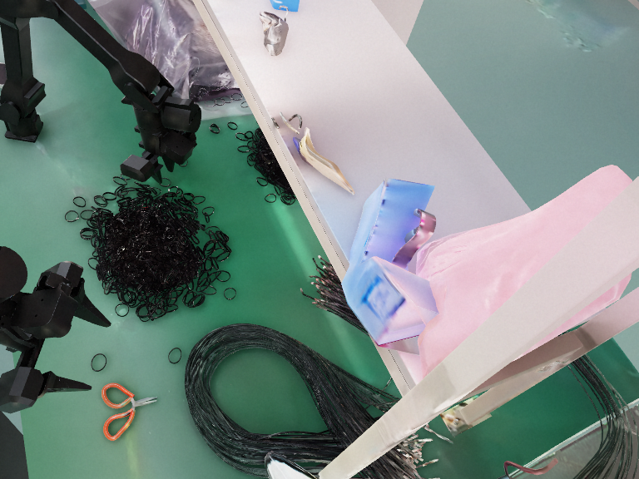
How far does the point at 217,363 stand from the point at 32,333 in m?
0.439

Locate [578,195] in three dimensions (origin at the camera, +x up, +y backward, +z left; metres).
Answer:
(0.039, -0.470, -0.229)

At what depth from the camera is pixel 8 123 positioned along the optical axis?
118.4 centimetres

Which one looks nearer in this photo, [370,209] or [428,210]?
[370,209]

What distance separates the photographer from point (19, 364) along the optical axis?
2.049 feet

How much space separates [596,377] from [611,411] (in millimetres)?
73

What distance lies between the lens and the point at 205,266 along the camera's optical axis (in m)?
1.096

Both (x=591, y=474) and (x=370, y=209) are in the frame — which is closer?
(x=370, y=209)

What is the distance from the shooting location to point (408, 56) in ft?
3.158

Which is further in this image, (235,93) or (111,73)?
(235,93)

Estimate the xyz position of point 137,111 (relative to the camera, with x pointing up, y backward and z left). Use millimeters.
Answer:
(252, -1053, 359)

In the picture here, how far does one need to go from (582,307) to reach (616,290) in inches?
1.36

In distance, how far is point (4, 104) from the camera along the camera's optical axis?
1.113 m

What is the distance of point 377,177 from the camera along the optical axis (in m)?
0.778

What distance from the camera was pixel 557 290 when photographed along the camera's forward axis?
0.347 meters

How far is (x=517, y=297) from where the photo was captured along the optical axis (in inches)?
15.00

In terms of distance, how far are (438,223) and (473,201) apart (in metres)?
0.080
